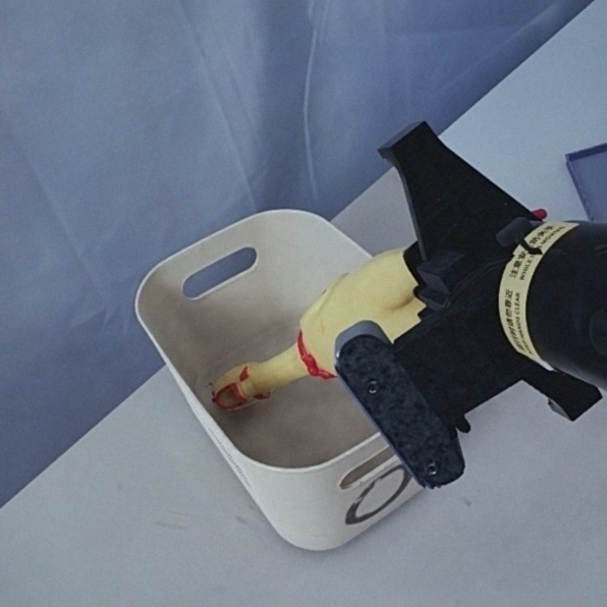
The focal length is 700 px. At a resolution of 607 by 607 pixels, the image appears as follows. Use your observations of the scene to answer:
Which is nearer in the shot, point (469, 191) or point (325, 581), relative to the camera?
point (469, 191)

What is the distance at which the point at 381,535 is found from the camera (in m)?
0.546

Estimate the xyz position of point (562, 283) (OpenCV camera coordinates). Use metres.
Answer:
(0.085, -0.007, 0.230)

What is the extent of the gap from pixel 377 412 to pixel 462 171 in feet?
0.380

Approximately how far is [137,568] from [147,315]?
20.3 cm

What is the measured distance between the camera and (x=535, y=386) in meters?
0.336

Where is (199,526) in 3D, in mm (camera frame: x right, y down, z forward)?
(-86, 185, 572)

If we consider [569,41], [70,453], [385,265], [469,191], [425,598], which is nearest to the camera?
[469,191]

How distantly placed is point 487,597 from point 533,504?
0.086 meters

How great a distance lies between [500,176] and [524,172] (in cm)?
2.8

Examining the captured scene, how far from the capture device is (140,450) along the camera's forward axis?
63.1 cm

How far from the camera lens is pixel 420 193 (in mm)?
314

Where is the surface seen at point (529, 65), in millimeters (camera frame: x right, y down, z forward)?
(313, -329, 972)

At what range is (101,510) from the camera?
594 millimetres

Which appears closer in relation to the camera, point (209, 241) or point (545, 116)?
point (209, 241)

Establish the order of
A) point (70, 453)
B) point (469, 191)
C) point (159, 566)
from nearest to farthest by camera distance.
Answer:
point (469, 191) → point (159, 566) → point (70, 453)

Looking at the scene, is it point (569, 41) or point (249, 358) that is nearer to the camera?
point (249, 358)

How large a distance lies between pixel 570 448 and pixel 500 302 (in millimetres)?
367

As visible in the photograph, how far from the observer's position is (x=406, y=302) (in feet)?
1.413

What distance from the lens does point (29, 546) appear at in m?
0.579

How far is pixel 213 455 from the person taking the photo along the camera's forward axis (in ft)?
2.027

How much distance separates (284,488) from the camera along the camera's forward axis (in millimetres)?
454

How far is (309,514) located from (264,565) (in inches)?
3.58
